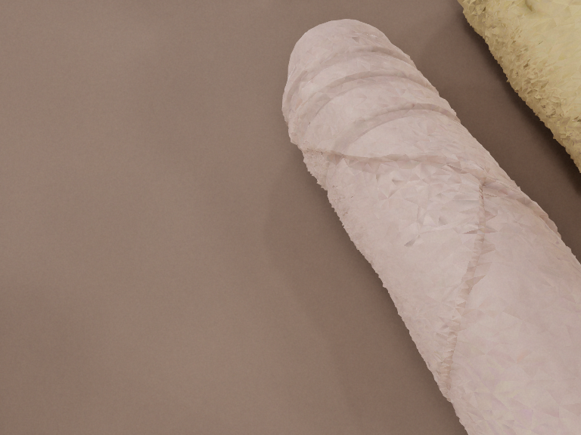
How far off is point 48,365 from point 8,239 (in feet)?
0.32

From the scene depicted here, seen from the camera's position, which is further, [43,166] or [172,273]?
[43,166]

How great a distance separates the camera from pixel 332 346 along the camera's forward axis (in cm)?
26.5

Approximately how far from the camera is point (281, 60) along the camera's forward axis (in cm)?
33.5

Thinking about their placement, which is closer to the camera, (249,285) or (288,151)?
(249,285)

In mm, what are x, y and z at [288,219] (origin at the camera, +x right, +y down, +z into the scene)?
(-1, 1, 295)

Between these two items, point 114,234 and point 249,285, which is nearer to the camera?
point 249,285

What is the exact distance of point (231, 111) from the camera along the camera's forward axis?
33.1 cm

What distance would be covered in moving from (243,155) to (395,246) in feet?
0.46

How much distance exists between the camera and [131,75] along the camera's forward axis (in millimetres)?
363

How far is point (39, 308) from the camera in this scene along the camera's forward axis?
0.32 meters

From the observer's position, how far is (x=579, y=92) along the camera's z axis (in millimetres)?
220

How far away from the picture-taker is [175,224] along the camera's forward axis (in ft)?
1.02

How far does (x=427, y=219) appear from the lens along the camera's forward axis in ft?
0.65

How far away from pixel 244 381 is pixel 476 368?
132mm

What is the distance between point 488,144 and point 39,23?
1.185 feet

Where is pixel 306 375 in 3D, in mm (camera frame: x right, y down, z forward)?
(8, 84, 263)
